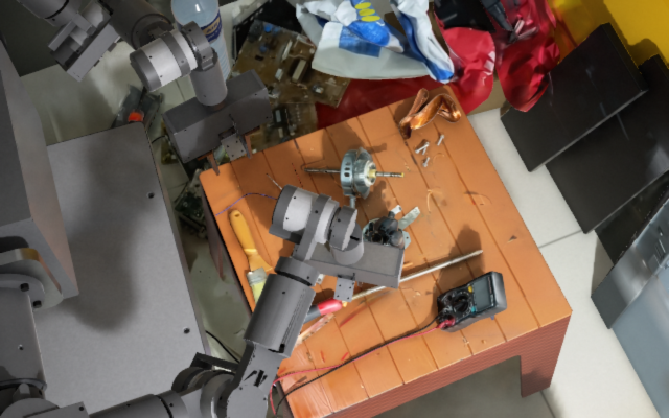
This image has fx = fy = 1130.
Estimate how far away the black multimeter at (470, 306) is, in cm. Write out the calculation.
True span ~ 6.0 cm
Edges: (463, 284), (475, 321)
Apparent span = sqrt((475 - 463)**2 + (321 - 284)**2) = 39 px
Depth = focal length * true span / apparent span = 1130 * 6.0 / 39 = 173.8 cm
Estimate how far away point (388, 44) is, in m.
2.155
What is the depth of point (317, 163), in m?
1.887
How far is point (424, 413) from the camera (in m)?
2.064
